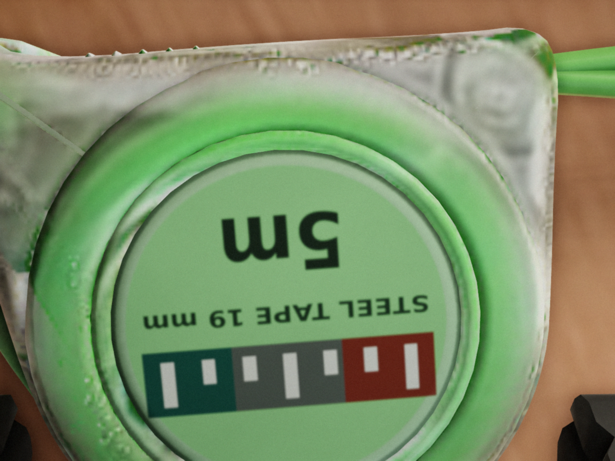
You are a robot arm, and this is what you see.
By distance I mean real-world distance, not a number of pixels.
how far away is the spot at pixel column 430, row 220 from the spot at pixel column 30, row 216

roughly 2 inches

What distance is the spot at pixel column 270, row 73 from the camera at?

roughly 3 inches

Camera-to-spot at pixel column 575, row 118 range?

roughly 4 inches

